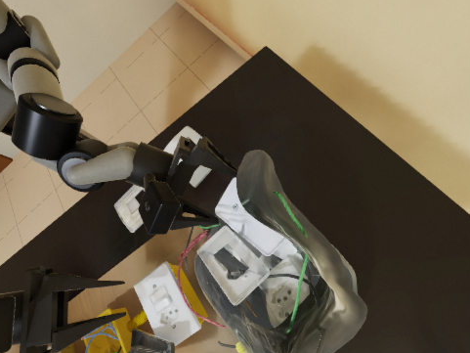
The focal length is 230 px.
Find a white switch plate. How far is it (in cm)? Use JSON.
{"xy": [168, 326], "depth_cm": 34.6}
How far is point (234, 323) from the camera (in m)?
0.334
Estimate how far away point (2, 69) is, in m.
0.389
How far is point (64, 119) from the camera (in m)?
0.261
